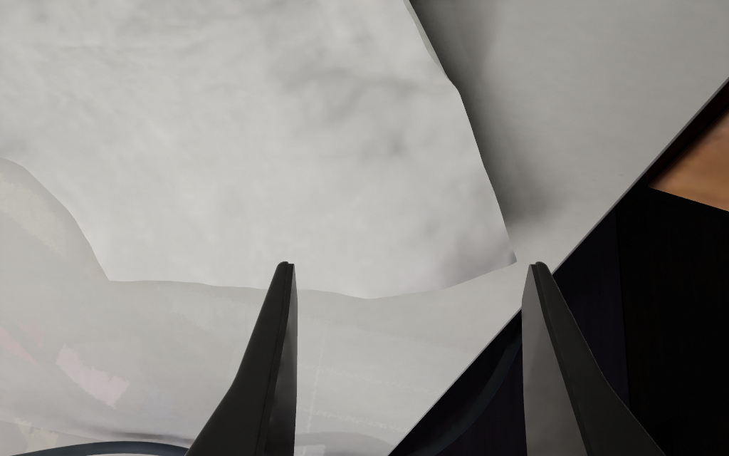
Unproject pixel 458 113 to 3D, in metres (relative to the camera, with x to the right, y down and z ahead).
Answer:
(0.026, -0.031, 0.202)

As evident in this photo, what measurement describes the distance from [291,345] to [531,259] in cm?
16.4

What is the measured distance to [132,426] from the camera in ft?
1.714

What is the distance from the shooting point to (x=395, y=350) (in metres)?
0.359

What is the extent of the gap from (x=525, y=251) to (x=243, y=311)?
5.54 inches

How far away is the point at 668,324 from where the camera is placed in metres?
1.286

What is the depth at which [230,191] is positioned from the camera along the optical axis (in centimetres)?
24.2

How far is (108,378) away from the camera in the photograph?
446 millimetres

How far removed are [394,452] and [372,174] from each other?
906 mm

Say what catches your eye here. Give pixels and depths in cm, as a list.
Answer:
- power cord (461,427): 51.9 cm

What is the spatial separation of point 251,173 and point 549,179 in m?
0.096

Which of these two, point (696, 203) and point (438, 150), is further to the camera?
point (696, 203)

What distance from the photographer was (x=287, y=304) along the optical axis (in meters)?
0.129

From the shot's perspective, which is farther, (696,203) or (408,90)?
(696,203)

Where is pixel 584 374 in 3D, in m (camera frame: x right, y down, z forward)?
(0.035, 0.023, 0.117)

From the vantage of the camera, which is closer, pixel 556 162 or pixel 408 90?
pixel 408 90

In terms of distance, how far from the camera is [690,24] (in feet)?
0.594

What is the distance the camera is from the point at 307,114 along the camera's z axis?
0.658 ft
